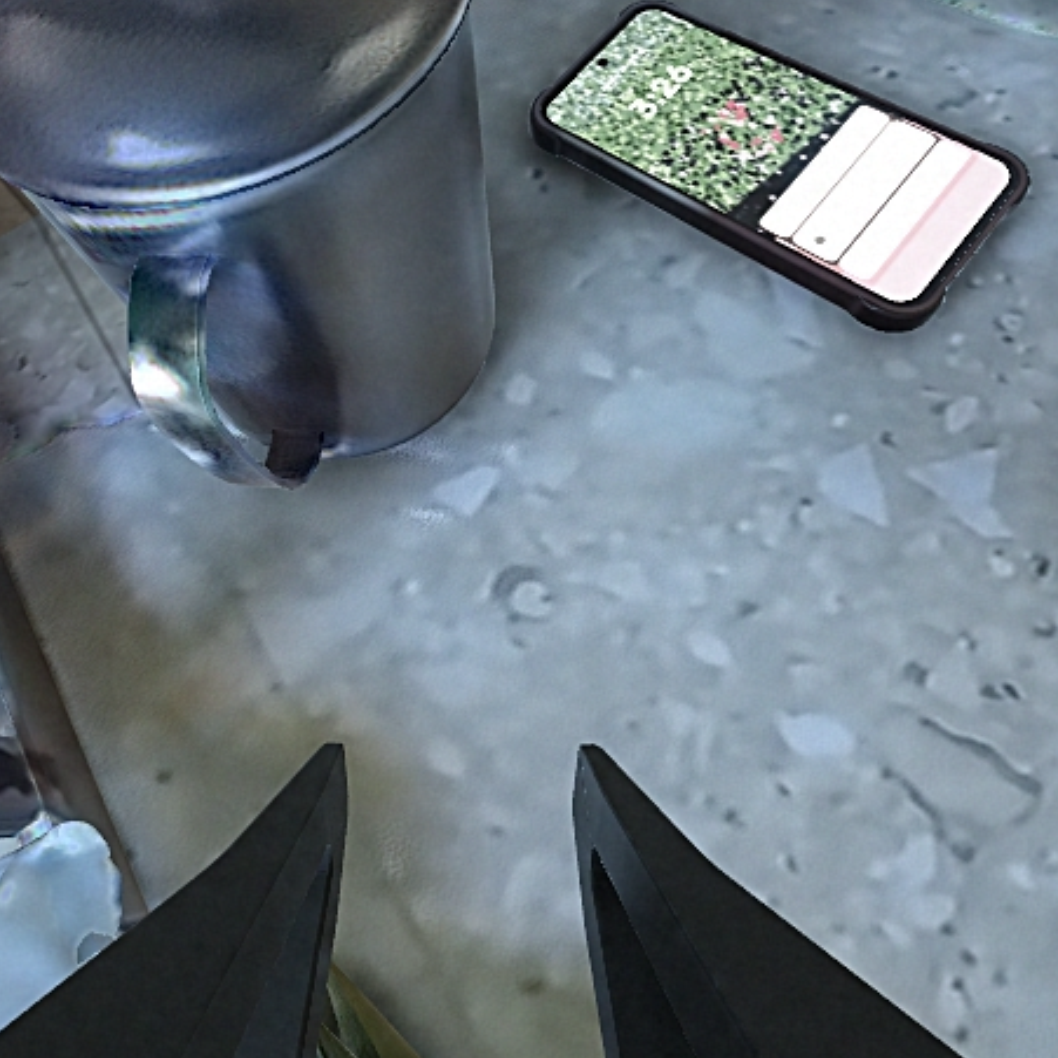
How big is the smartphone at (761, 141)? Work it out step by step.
Real span ≈ 16.6 cm
Endpoints: (589, 47), (970, 256)
Apparent span = √((970 − 589)² + (256 − 47)²) = 435 px
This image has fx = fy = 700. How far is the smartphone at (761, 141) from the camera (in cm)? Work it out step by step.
Distance = focal length × real span / apparent span = 700 × 16.6 / 435 = 26.7 cm
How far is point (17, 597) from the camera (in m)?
0.24
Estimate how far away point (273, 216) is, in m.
0.14
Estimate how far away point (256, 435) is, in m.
0.24
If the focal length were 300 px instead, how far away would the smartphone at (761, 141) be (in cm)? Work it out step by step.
Distance = focal length × real span / apparent span = 300 × 16.6 / 435 = 11.4 cm
